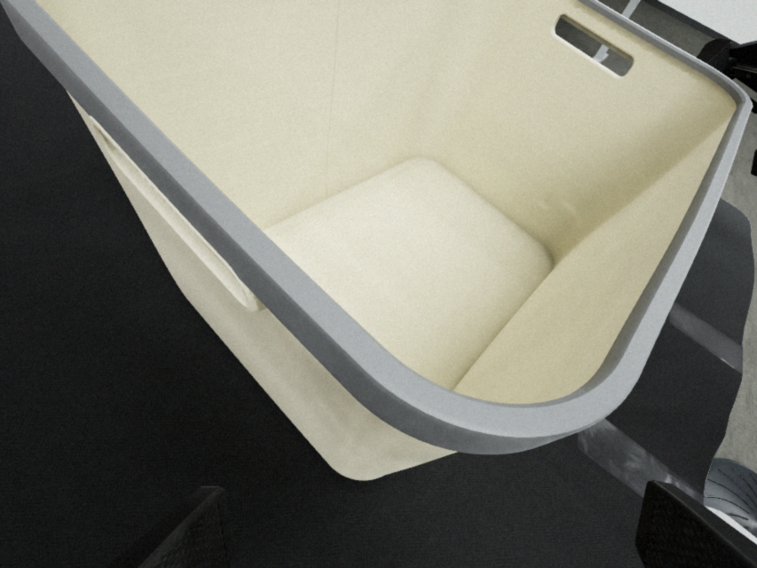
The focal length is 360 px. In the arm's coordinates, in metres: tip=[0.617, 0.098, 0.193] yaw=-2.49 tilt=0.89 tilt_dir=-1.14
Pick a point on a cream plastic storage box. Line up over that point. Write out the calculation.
Cream plastic storage box: pixel (477, 278)
Spot straight below the gripper: (347, 526)
Error right in the picture ≈ 0.110 m
Error up in the picture ≈ 0.207 m
Picture right, in the arm's axes = (cos(yaw), sin(yaw)) = (cos(-2.49), sin(-2.49)) = (-0.795, -0.606)
Picture up, in the arm's axes = (-sin(yaw), cos(yaw)) = (0.606, -0.795)
Move = error right * picture right + error up * picture up = 0.110 * (-0.795, -0.606) + 0.207 * (0.606, -0.795) = (0.038, -0.231) m
Goal = tip + move = (0.617, 0.098) + (0.038, -0.231) = (0.655, -0.133) m
Length of the move = sqrt(0.038^2 + (-0.231)^2) = 0.234 m
Lined up to begin with (within 0.02 m)? 0.234 >= 0.02, so no
